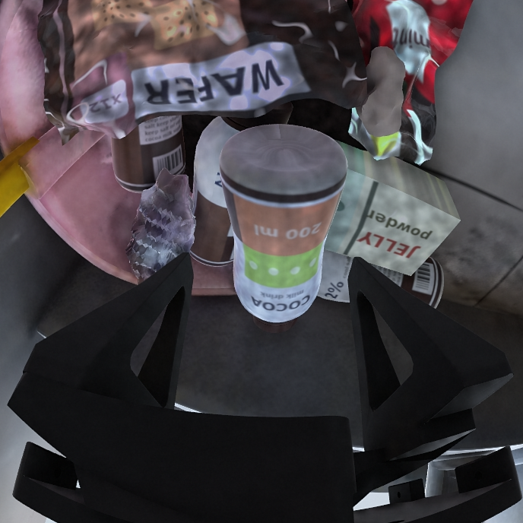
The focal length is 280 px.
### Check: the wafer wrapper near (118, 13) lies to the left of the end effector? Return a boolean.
True

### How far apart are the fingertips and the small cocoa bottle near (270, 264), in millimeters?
9mm

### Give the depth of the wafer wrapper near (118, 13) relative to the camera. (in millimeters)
80mm

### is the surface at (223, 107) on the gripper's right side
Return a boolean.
False

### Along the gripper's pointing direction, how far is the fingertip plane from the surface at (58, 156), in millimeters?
60mm

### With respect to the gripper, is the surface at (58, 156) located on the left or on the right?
Left

